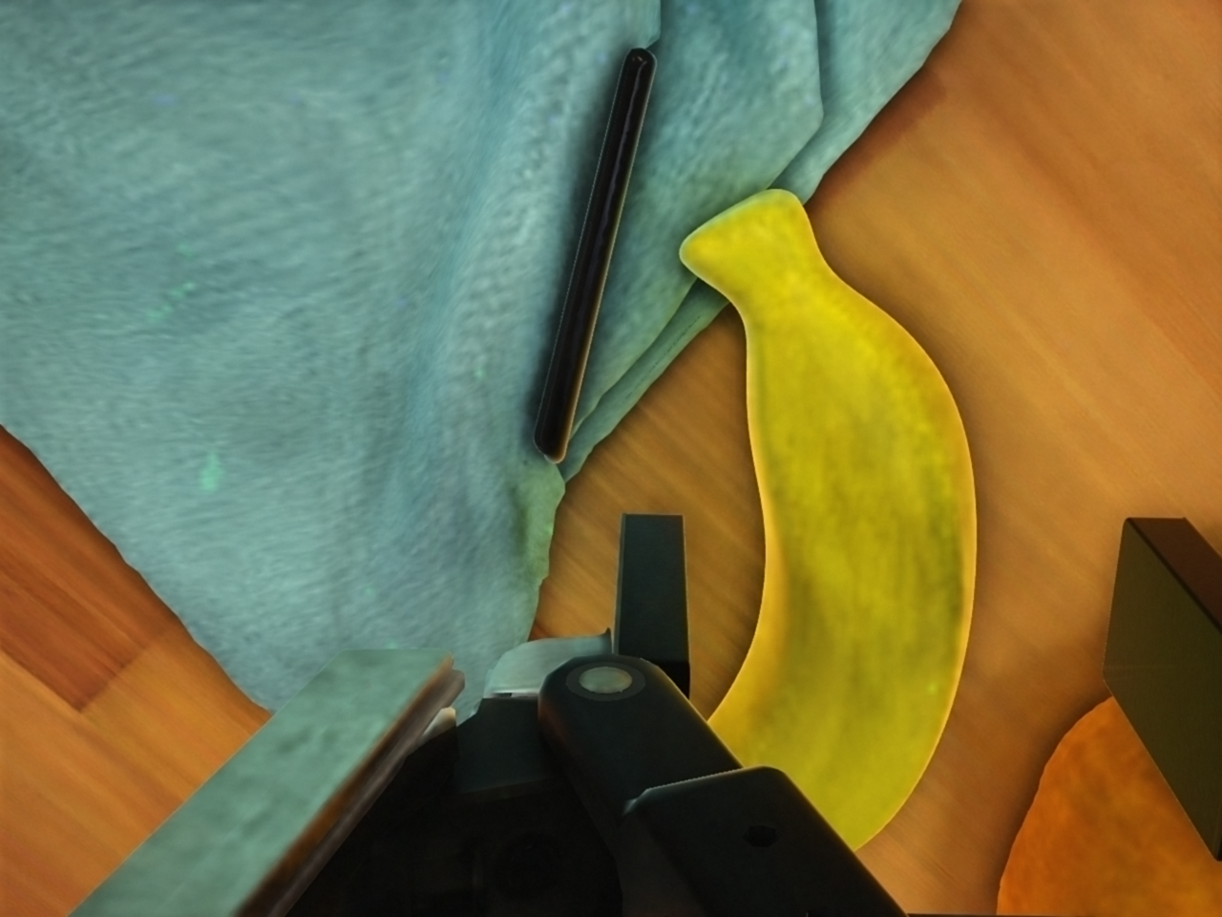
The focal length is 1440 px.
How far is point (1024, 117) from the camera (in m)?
0.182
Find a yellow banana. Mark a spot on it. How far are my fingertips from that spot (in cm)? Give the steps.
Where the fingertips would meet: pixel (892, 572), depth ≈ 17.2 cm
Yellow banana: pixel (847, 419), depth ≈ 16.6 cm
Forward = object depth - fingertip depth = 16.6 - 17.2 = -0.6 cm
Right of the fingertips ≈ -0.6 cm
Down from the fingertips ≈ -1.8 cm
Straight-line distance = √(forward² + right² + down²) = √((-0.6)² + (-0.6)² + (-1.8)²) = 2.0 cm
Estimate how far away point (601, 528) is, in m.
0.202
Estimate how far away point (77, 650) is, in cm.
21.0
